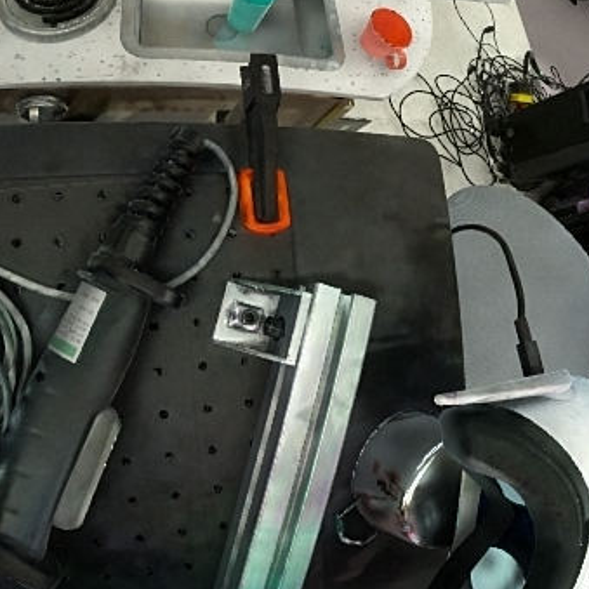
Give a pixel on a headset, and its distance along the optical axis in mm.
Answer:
(534,499), 173 mm

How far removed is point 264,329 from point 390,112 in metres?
1.094

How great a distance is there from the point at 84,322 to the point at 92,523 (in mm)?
124

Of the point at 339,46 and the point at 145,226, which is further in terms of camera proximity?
the point at 339,46

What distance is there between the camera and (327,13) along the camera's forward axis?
475 mm

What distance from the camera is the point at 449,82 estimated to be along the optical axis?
4.185 ft

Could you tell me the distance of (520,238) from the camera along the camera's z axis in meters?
0.681

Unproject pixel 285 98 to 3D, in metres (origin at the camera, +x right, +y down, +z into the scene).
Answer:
(-0.009, -0.213, 0.471)

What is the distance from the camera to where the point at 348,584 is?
300 millimetres

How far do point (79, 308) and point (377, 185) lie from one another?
0.218 meters

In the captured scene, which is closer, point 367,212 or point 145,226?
point 145,226

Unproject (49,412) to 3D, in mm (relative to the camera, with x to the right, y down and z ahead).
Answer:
(-114, 58, 192)

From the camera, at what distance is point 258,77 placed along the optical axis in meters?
0.244

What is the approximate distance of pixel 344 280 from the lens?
30.8 cm

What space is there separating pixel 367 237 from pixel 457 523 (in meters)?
0.205

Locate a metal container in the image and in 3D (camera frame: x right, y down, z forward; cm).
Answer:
(424, 504), at (8.0, 13.0, 25.7)

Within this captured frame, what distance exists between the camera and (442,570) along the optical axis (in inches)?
9.90

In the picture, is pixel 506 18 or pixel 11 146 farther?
pixel 506 18

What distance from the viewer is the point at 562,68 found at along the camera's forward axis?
1.548m
